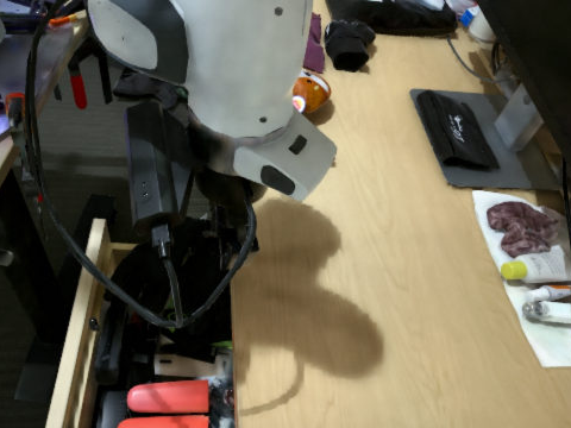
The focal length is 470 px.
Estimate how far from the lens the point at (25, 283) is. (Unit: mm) 932
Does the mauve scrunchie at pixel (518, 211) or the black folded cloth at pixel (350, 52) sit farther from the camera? black folded cloth
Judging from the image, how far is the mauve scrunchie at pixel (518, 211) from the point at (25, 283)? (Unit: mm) 907
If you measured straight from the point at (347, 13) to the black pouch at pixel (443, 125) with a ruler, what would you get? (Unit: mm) 371
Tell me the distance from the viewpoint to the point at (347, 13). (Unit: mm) 1019
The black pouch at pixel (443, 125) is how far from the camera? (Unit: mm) 814
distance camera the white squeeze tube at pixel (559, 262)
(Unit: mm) 686
